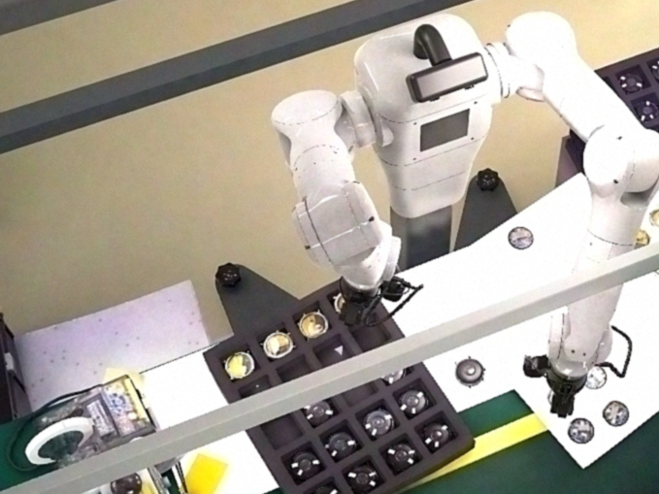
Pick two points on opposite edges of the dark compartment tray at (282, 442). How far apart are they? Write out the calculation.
Real span ≈ 33.8 cm
Edges: (277, 484), (445, 394)
Apparent span = √((445 - 277)² + (484 - 394)²) = 191 px
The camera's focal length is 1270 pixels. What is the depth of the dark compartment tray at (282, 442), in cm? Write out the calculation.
Depth = focal length × real span / apparent span = 1270 × 33.8 / 191 = 224.7 cm
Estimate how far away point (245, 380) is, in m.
2.307
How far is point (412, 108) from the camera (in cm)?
203.4
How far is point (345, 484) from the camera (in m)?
2.234
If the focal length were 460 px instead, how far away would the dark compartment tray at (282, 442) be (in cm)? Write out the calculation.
Depth = focal length × real span / apparent span = 460 × 33.8 / 191 = 81.4 cm
